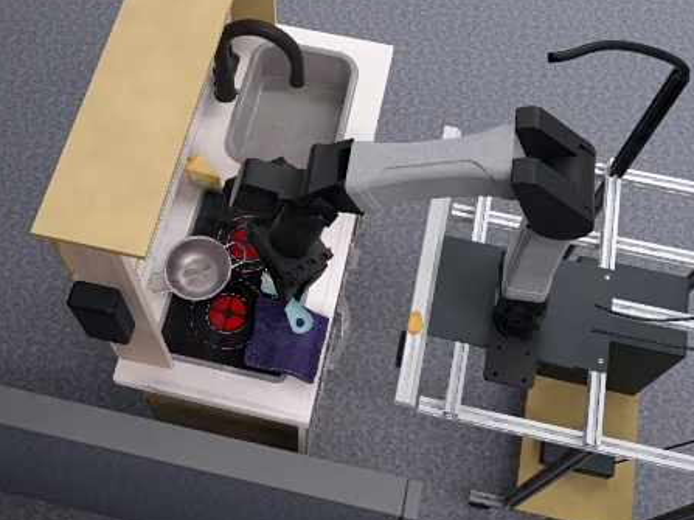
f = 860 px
the silver metal container near column 196, row 270 compared to the spot at column 340, row 454, nearer ... silver metal container near column 196, row 270
the spot at column 48, row 398-the spot at column 10, row 142 closer to camera ... spot at column 48, row 398
lens-to-spot at column 317, row 267 distance (m) ... 1.10
the silver metal container near column 196, row 270 distance from the spot at column 207, row 84 (m) ... 0.32
